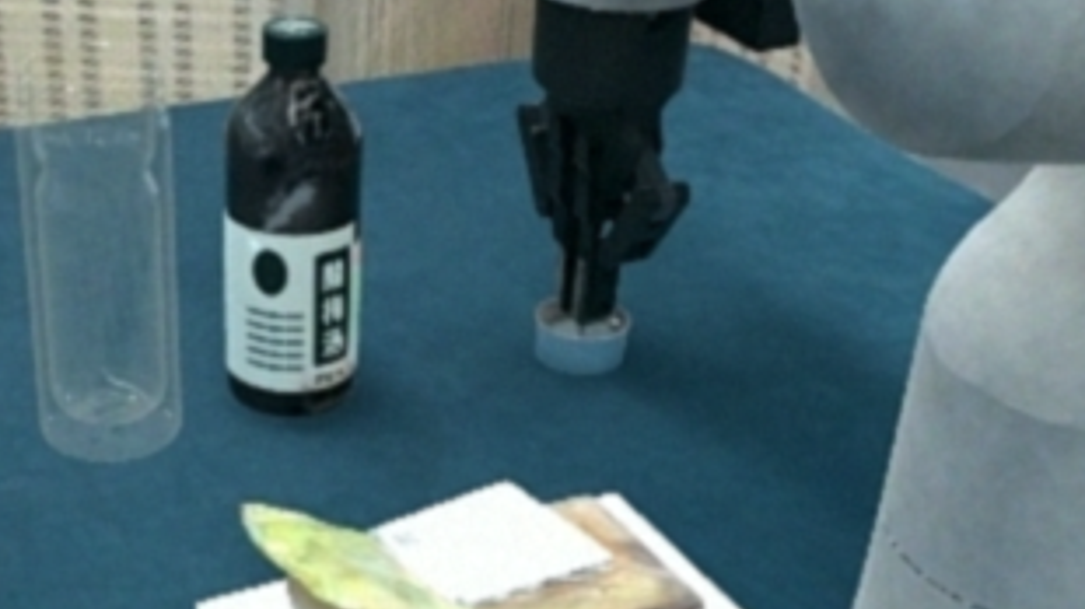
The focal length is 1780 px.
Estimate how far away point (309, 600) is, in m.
0.712
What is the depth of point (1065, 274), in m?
0.489
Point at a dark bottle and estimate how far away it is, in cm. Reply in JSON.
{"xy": [302, 127], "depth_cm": 80.3}
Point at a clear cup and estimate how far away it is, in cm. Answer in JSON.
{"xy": [64, 106], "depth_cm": 74.5}
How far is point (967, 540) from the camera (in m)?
0.516
